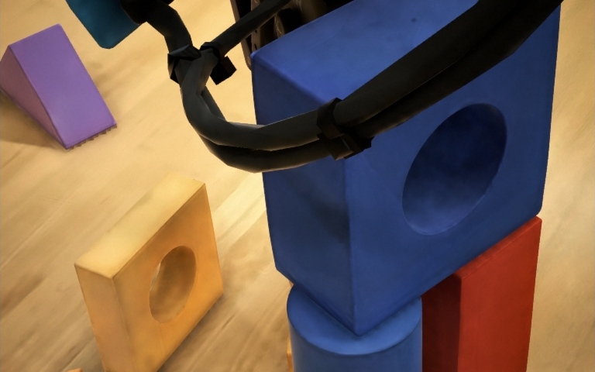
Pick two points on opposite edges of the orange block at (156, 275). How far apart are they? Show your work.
Physical span ≈ 8.1 cm
Endpoints: (95, 337), (212, 220)
Span in the image = √((212 - 95)² + (337 - 220)²) = 165 px
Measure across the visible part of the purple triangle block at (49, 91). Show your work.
Physical span ≈ 7.5 cm
Endpoints: (20, 39), (79, 143)
Span in the image = √((79 - 20)² + (143 - 39)²) = 120 px
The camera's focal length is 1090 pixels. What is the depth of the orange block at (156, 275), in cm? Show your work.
Distance = focal length · physical span / span in the image = 1090 · 8.1 / 165 = 53.5 cm
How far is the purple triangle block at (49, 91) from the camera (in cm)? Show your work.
Distance = focal length · physical span / span in the image = 1090 · 7.5 / 120 = 68.1 cm
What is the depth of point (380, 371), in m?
0.30
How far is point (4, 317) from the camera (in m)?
0.58
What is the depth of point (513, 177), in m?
0.31
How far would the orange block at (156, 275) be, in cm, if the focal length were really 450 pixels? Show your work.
Distance = focal length · physical span / span in the image = 450 · 8.1 / 165 = 22.1 cm
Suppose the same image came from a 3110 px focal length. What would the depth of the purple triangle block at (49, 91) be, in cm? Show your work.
Distance = focal length · physical span / span in the image = 3110 · 7.5 / 120 = 194.4 cm
